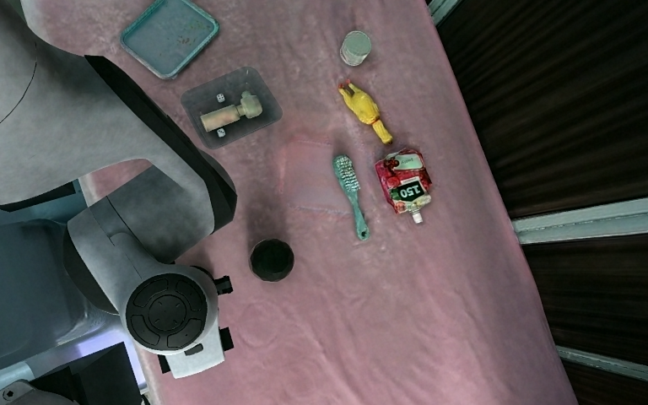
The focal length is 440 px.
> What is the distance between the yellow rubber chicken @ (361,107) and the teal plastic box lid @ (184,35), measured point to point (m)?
Somewhere around 0.348m.
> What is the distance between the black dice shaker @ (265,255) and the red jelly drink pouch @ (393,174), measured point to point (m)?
Somewhere around 0.285m.
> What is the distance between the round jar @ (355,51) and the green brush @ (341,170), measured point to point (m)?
Somewhere around 0.227m.
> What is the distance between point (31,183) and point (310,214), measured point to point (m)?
Somewhere around 0.565m.
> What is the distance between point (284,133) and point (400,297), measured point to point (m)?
Somewhere around 0.373m.
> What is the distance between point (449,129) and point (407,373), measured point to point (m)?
Somewhere around 0.483m.
